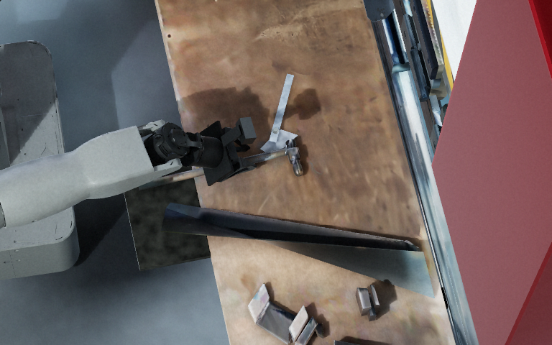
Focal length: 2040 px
dist the spot at (338, 154) to the bent metal channel at (298, 238): 0.2 meters
depth reading for the bent metal channel at (298, 238): 3.7 meters
sensor-to-metal bracket at (269, 320) distance: 3.7 meters
the spot at (100, 164) depth estimate: 3.6 meters
